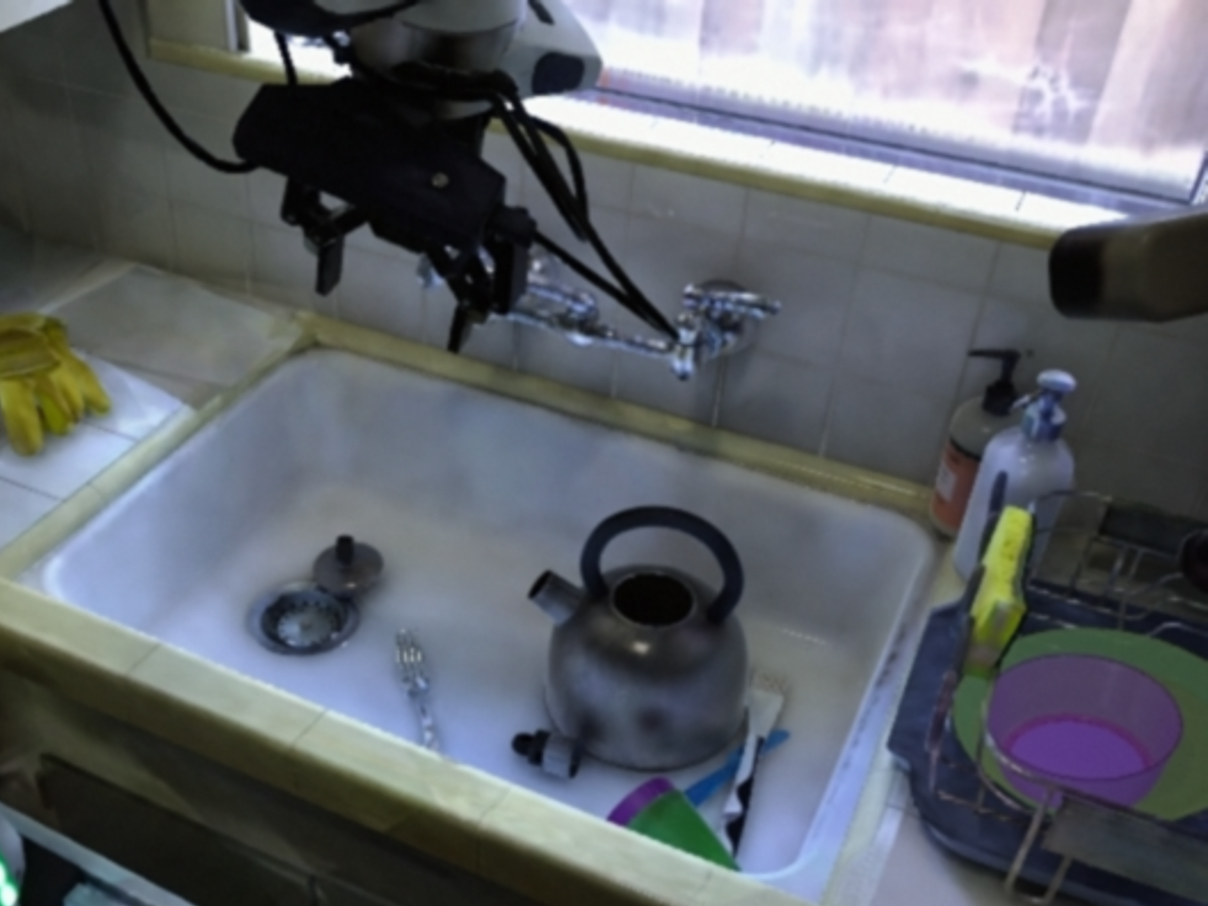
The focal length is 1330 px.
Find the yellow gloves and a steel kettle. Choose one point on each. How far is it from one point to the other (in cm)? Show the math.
Yellow gloves: pixel (3, 343), depth: about 134.5 cm
Steel kettle: pixel (608, 678), depth: about 116.5 cm
Offset in the image plane: about 67.7 cm
Depth offset = 134.5 - 116.5 = 18.0 cm
Total distance = sqrt(offset in the image plane^2 + depth offset^2) = sqrt(67.7^2 + 18.0^2) = 70.1 cm
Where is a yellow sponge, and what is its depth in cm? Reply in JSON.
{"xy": [992, 626], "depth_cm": 88.4}
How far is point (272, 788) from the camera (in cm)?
104.4
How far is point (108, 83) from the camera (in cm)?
143.8
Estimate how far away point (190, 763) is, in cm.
108.1
